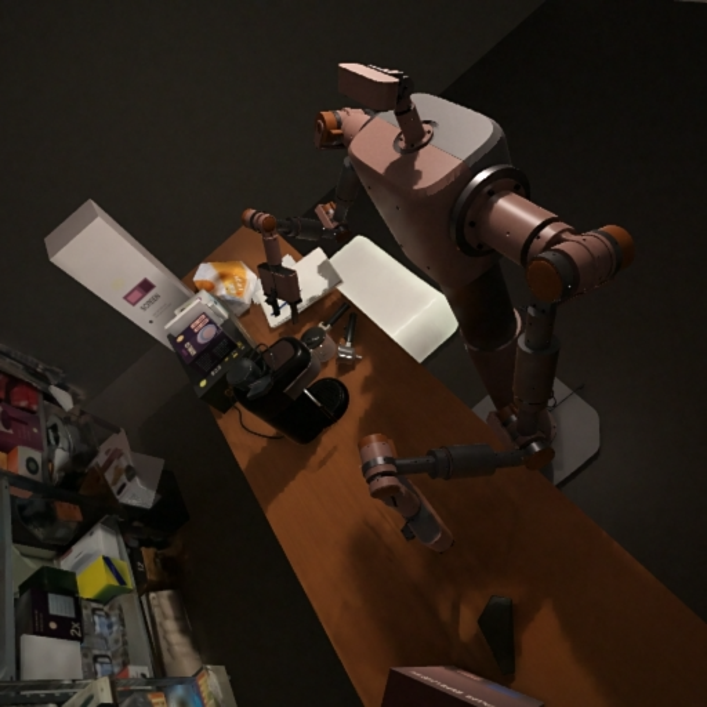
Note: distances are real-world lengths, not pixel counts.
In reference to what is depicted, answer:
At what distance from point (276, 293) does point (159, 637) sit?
1.652m

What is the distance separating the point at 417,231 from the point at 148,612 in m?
2.097

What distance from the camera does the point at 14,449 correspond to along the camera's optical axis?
2.224 m

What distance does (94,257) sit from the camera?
1.486 metres

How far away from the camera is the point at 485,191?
79.2cm

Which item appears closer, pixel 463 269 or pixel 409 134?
pixel 409 134

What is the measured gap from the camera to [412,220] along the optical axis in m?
0.892

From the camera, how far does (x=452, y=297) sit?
1.194 meters

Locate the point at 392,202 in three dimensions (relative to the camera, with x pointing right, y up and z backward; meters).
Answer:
(0.076, 0.291, -0.909)

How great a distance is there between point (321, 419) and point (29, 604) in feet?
4.536

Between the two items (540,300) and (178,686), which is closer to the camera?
(540,300)

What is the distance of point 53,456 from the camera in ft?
8.336

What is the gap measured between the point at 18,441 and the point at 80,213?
134.7 centimetres

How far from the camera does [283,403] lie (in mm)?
1223

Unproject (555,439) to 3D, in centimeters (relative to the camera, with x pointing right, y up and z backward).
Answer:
(82.3, -35.1, -191.9)

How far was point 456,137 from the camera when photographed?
2.755 ft

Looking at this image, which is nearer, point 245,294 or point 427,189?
point 427,189
